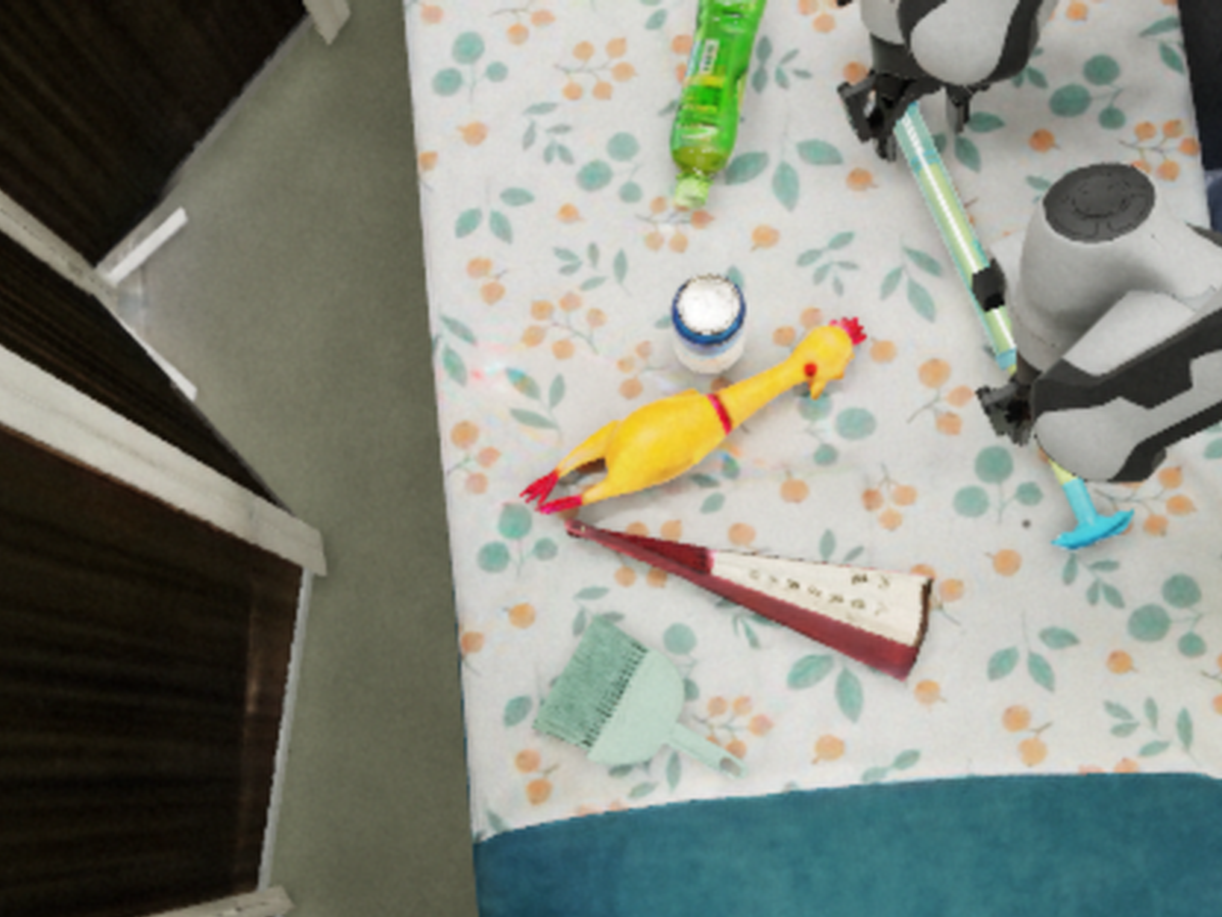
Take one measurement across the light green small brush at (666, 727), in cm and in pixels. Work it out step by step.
Physical span ≈ 19.2 cm
Endpoints: (564, 669), (748, 774)
Span in pixels = sqrt((748 - 564)^2 + (774 - 669)^2) = 212 px
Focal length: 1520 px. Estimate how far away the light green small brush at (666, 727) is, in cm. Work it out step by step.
Depth = focal length * physical span / span in pixels = 1520 * 19.2 / 212 = 137.7 cm
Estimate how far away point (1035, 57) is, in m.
1.400
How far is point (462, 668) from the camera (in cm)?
144.6
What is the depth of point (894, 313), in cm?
140.1
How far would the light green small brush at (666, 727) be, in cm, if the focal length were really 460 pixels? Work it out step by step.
Depth = focal length * physical span / span in pixels = 460 * 19.2 / 212 = 41.7 cm
